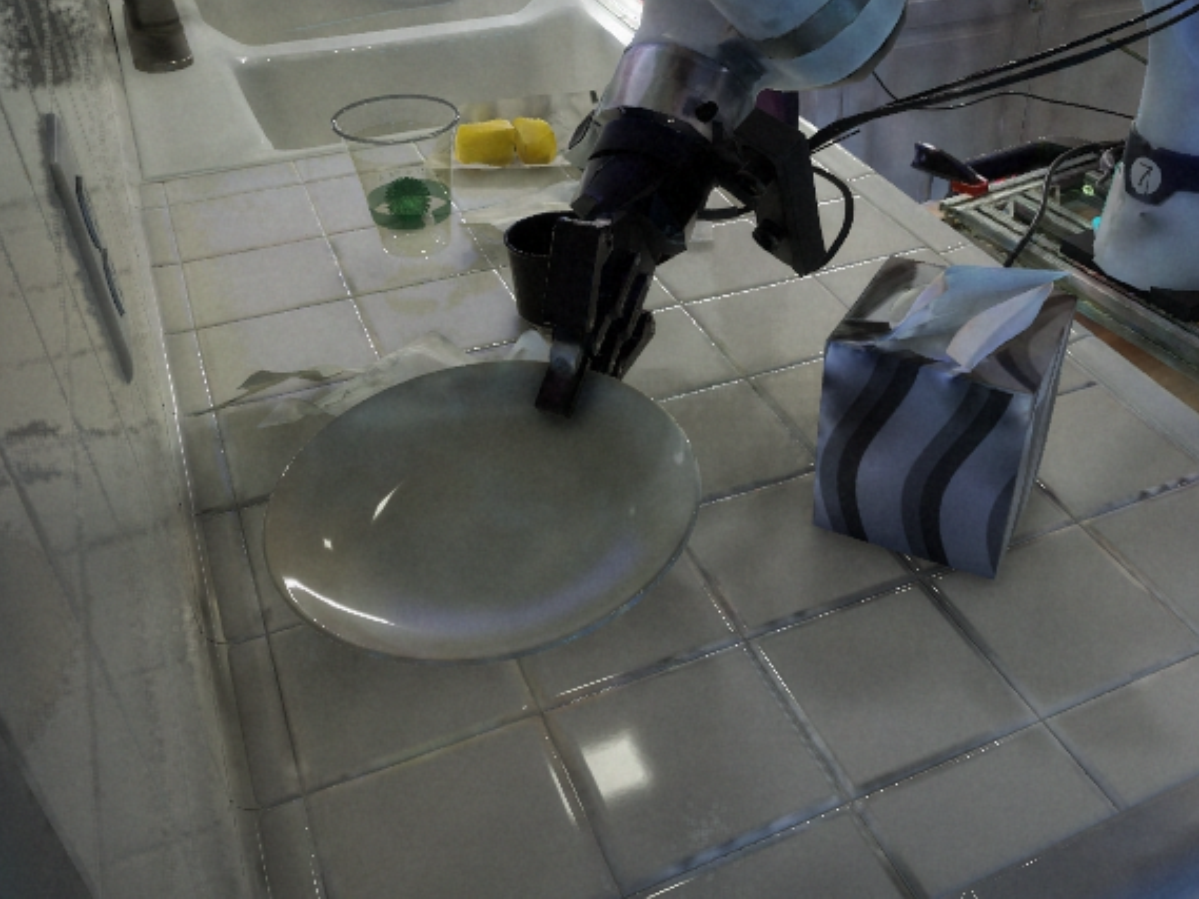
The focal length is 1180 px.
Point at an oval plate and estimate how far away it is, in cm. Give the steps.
Position in the image: (441, 571)
Opposite edges: (263, 557), (699, 469)
Size in pixels = sqrt((699 - 263)**2 + (557 - 469)**2) = 445 px
True size ~ 21.6 cm
Distance = focal length * true size / size in pixels = 1180 * 21.6 / 445 = 57.3 cm
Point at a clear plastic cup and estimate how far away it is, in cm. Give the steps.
Position in the image: (401, 198)
Opposite edges: (395, 94), (395, 258)
Size in pixels = 258 - 94 = 164 px
True size ~ 12.9 cm
Distance = focal length * true size / size in pixels = 1180 * 12.9 / 164 = 92.8 cm
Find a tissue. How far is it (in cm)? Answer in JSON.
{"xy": [1004, 310], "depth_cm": 57.7}
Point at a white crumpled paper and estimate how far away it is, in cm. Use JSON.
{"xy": [403, 365], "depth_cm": 78.5}
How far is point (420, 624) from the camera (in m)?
0.554
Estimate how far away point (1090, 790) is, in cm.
55.1
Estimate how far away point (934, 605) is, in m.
0.647
